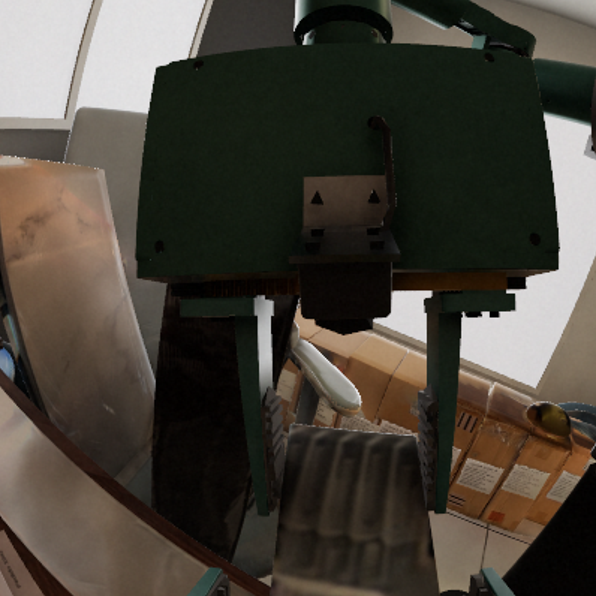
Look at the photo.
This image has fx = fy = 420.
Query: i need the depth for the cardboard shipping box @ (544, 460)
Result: ~1274 mm
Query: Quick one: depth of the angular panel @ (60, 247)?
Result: ~653 mm
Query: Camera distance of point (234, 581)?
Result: ~288 mm
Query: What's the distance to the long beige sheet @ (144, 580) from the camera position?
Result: ~267 mm
